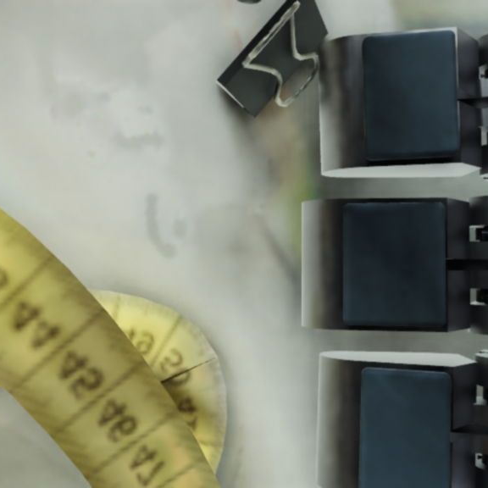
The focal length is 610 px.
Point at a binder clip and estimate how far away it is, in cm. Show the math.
Position in the image: (258, 74)
Opposite edges: (241, 106), (321, 15)
Size in pixels = sqrt((321 - 241)^2 + (106 - 15)^2) = 121 px
Actual size: about 2.7 cm
Distance = focal length * actual size / size in pixels = 610 * 2.7 / 121 = 13.6 cm
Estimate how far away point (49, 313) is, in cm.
8.5
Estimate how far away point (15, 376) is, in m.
0.083
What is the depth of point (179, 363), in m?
0.121
